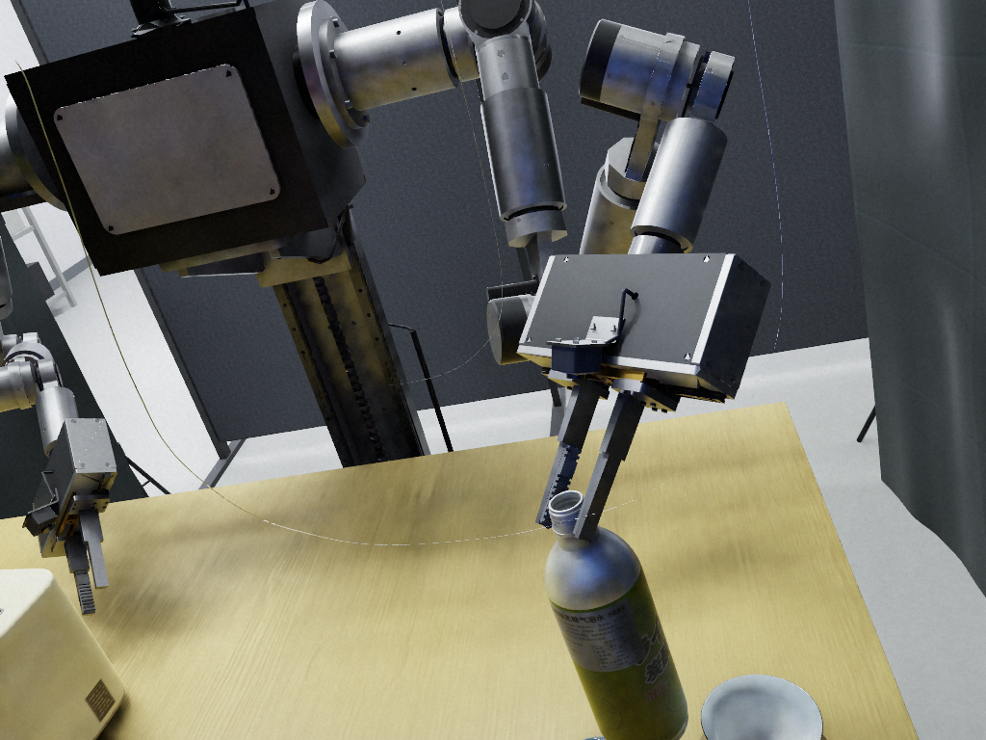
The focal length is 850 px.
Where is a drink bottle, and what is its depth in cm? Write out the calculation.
Position in the image: (652, 707)
Edges: (562, 635), (654, 604)
Size in the image = √((654 − 562)² + (635 − 604)²) = 97 px
Real size ≈ 6.4 cm
Distance from the camera = focal length × real size ÷ size in the image = 850 × 6.4 ÷ 97 = 56.1 cm
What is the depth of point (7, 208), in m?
1.014
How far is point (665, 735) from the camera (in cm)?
58.1
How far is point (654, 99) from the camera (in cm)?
57.9
